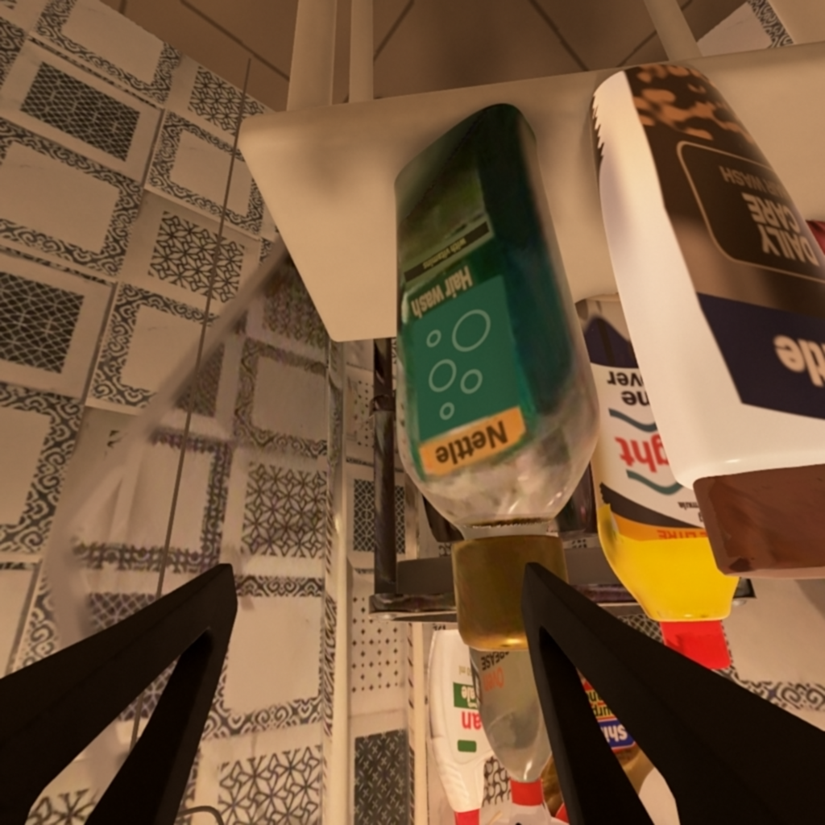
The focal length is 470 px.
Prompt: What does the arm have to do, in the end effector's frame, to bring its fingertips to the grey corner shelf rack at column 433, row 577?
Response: 3.6 cm to the right, then 24.2 cm down, then 28.2 cm forward

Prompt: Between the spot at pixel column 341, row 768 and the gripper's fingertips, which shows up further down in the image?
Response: the spot at pixel column 341, row 768

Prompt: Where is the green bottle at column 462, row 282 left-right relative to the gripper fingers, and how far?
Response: 3.1 cm to the right

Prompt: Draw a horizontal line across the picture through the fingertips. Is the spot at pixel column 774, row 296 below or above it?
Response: above

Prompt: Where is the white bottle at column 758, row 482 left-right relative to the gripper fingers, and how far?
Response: 10.8 cm to the right

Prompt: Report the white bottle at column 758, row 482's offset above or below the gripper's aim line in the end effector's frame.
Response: 1.4 cm up

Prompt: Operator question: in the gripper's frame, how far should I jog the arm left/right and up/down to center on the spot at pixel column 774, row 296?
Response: 12.7 cm to the right, then 6.2 cm up

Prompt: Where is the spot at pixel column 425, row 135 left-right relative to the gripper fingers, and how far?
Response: 1.9 cm to the right

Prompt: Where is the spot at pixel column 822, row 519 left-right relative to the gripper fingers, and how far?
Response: 12.0 cm to the right

